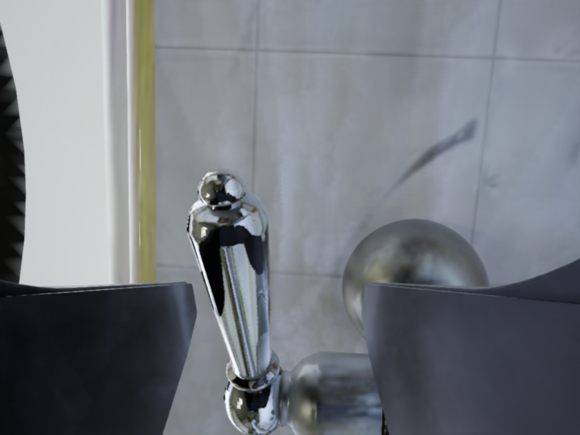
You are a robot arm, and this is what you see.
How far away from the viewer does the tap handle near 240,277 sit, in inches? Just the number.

3.6

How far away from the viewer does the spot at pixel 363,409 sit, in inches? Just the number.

4.4

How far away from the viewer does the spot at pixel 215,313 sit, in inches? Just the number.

4.1

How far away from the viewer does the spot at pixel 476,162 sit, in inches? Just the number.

8.0

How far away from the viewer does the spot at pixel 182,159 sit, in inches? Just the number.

8.3

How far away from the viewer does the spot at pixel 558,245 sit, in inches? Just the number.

8.2

